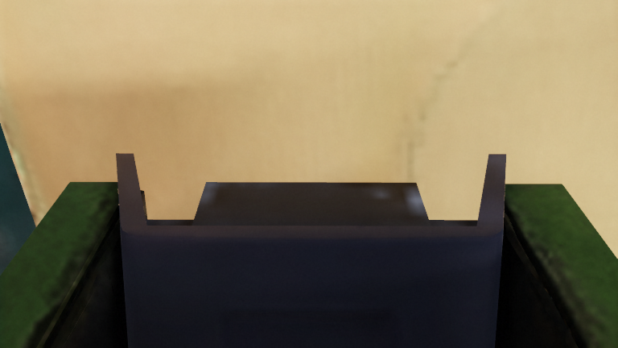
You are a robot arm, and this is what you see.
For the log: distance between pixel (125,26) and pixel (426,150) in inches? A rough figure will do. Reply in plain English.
It comes to 3 inches.
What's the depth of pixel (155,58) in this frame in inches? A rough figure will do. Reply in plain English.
I'd estimate 5 inches.
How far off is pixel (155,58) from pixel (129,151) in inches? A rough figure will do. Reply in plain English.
Around 1 inch, point to point.
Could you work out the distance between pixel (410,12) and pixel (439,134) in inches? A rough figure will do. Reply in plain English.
approx 1 inch
